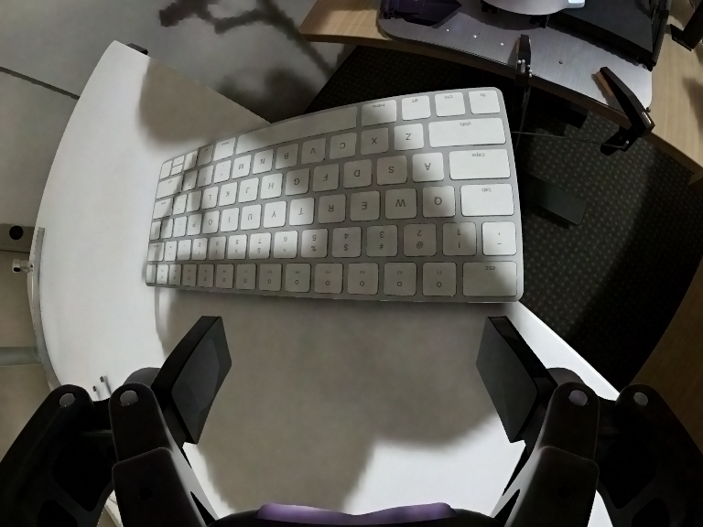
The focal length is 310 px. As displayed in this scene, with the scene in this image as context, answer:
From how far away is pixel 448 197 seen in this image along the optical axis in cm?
14.2

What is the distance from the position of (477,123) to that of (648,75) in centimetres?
38.7

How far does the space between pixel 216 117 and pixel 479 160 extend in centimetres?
20.6

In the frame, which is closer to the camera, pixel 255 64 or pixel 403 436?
pixel 403 436

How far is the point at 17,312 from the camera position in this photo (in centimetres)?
49.8

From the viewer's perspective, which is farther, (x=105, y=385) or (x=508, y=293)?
(x=105, y=385)

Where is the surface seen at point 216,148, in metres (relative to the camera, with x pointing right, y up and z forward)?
(-0.103, 0.087, 0.210)

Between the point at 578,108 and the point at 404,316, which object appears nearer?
the point at 404,316

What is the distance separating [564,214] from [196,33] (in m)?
1.288

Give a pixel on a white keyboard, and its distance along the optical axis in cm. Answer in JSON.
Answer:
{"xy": [232, 201], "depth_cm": 19.5}

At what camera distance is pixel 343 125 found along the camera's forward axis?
0.554 ft

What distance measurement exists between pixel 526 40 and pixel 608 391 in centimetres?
39.2

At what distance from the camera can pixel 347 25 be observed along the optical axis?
15.76 inches

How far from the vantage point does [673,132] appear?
0.699 feet

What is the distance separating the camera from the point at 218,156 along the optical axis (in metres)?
0.207

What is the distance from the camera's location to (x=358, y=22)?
1.289ft

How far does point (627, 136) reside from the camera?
0.256 meters

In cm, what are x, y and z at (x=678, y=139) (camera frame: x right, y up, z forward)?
(41.5, 15.7, 21.0)
